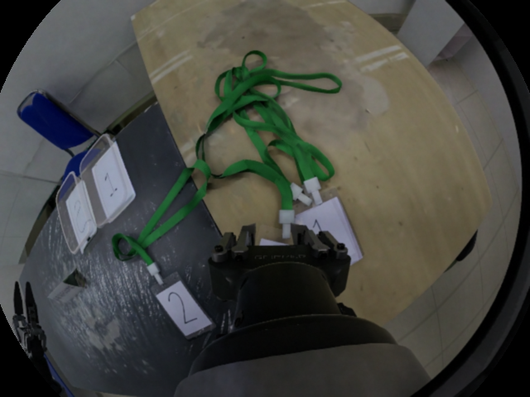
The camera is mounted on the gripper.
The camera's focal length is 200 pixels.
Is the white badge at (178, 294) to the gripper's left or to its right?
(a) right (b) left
b
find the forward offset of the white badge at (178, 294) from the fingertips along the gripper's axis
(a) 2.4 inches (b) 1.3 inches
b
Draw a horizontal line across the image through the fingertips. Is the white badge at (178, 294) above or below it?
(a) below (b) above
a
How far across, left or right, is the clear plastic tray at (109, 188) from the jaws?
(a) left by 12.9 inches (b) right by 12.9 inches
a
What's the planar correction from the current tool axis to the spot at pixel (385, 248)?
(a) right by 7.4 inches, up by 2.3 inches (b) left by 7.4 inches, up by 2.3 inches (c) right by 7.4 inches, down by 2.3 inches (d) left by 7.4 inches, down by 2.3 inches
c
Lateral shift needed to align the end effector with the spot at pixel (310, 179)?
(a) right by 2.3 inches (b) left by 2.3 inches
a
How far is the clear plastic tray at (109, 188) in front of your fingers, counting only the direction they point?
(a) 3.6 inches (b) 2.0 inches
a
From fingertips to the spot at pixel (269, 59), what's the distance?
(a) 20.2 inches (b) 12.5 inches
b
